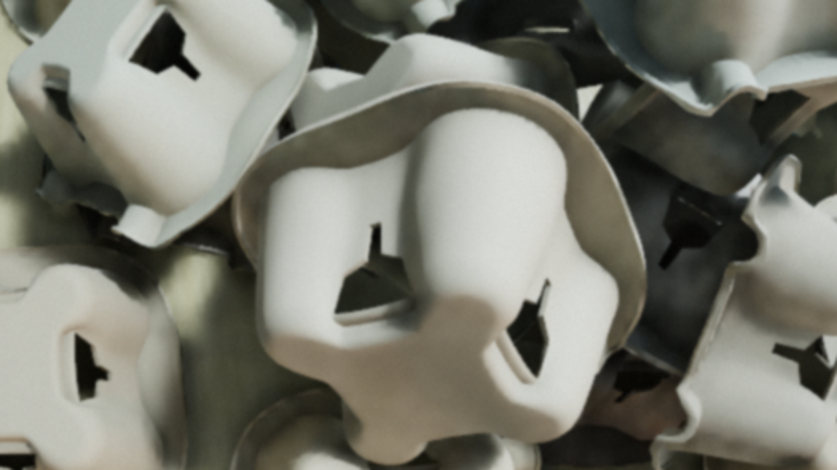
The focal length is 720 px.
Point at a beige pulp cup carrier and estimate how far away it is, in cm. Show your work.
Position in the image: (423, 172)
Endpoints: (404, 89), (482, 433)
Size in the image = √((482 - 404)² + (433 - 89)²) = 353 px
True size ≈ 8.6 cm
Depth = focal length × true size / size in the image = 720 × 8.6 / 353 = 17.5 cm
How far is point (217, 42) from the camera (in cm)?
22.0
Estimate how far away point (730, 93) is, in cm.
14.8
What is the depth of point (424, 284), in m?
0.15
